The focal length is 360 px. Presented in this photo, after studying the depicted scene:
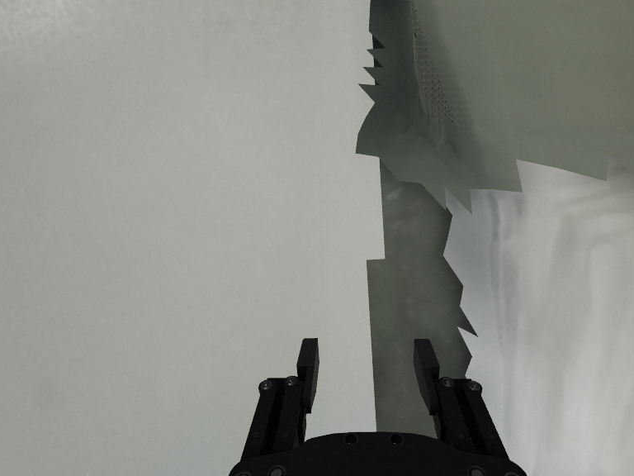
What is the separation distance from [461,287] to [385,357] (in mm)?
58

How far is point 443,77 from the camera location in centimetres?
12.8

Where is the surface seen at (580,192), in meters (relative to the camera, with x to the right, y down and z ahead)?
(0.123, -0.021, 0.155)

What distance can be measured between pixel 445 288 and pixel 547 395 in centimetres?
6.7

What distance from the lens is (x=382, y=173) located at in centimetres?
19.5

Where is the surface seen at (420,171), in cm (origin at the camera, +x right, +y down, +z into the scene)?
(4.9, -3.0, 15.9)

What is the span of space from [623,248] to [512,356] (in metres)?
0.070

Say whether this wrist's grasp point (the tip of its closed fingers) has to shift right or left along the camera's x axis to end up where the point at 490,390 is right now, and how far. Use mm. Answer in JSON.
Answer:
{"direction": "right", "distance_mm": 66}

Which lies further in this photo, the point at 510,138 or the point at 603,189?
the point at 603,189

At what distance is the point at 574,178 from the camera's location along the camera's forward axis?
156 mm

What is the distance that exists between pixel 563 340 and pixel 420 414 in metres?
0.087

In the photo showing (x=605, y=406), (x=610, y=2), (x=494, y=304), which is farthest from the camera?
(x=494, y=304)

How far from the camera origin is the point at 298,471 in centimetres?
11.0

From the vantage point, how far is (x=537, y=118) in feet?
0.401

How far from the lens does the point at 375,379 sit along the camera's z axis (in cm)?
20.0

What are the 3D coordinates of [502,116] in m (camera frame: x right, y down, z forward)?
(0.068, -0.044, 0.124)

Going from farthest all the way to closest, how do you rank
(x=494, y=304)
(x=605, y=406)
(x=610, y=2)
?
(x=494, y=304), (x=605, y=406), (x=610, y=2)

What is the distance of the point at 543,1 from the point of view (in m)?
0.111

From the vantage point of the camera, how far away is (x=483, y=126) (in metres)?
0.129

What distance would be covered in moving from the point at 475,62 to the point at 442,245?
100mm

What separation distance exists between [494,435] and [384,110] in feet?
0.475

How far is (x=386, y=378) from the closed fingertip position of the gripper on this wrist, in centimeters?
3.7

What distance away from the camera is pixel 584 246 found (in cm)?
15.2

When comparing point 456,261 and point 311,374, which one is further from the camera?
point 456,261

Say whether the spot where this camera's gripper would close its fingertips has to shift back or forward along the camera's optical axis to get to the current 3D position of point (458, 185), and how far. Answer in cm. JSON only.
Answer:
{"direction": "back", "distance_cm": 2.4}

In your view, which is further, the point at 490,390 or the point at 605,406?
the point at 490,390

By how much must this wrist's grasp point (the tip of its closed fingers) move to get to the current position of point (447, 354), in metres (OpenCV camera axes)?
(0.050, 0.008, 0.022)
